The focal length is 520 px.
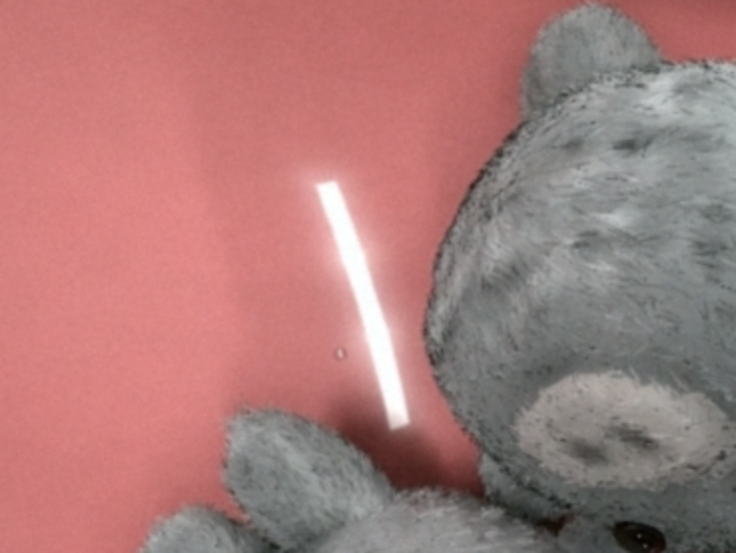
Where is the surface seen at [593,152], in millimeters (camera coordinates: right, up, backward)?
(28, 15, -59)

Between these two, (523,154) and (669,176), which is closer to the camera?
(669,176)

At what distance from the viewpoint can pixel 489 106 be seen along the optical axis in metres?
0.133

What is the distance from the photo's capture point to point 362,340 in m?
0.136

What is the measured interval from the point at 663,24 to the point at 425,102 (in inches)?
2.51

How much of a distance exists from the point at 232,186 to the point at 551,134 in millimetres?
96

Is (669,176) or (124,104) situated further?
(124,104)

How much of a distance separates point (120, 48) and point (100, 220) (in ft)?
0.143

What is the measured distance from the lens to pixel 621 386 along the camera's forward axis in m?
0.056

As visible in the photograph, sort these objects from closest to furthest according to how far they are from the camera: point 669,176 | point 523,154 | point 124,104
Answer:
point 669,176 → point 523,154 → point 124,104

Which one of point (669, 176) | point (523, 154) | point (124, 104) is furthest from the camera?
point (124, 104)

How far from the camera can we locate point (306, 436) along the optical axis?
0.102m

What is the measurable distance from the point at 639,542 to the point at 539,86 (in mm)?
90

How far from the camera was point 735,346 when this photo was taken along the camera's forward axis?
4.5cm

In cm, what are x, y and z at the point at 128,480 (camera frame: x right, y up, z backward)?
(-5.8, -5.5, -15.0)

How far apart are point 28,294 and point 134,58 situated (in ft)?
0.218

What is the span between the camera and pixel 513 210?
70 millimetres

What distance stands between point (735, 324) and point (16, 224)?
17.0 cm

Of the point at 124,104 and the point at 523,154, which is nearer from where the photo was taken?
the point at 523,154

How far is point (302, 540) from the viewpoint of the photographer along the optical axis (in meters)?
0.098

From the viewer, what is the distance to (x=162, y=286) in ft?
0.496

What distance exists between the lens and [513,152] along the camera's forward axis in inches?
3.12

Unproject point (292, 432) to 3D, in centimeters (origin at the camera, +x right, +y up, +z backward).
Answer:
(-1.2, -3.1, -10.2)
